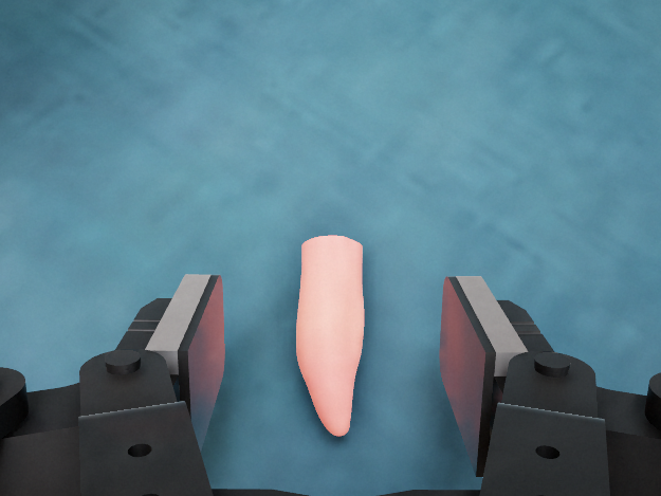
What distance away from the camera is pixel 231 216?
0.209 metres

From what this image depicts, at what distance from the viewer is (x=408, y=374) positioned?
0.192m

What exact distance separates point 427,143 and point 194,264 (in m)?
0.075

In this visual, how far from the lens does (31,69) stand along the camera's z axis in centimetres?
22.7

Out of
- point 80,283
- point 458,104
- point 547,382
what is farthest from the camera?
point 458,104

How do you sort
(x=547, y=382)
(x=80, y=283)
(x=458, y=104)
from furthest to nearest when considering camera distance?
(x=458, y=104) > (x=80, y=283) > (x=547, y=382)

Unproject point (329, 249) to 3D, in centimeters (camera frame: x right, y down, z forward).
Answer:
(0.0, 0.0, 18.9)

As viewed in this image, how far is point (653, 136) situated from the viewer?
0.223 m

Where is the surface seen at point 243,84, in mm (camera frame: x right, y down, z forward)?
(-26, -49, 227)

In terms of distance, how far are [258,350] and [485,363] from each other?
0.286ft

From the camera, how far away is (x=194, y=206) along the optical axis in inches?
8.27

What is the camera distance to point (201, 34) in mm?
234

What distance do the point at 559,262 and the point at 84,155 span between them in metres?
0.134

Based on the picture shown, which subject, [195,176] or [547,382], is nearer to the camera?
[547,382]

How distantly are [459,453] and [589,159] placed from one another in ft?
0.304

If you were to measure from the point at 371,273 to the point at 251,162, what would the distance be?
47 millimetres

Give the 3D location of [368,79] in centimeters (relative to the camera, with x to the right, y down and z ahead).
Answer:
(1.1, -5.0, 22.9)

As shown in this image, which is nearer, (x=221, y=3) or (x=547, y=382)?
(x=547, y=382)

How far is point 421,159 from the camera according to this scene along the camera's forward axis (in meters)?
0.218

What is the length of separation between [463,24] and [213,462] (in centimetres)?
15.0

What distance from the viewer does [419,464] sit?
183mm

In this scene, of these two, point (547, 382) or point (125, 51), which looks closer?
point (547, 382)

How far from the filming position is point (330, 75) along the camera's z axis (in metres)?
0.229
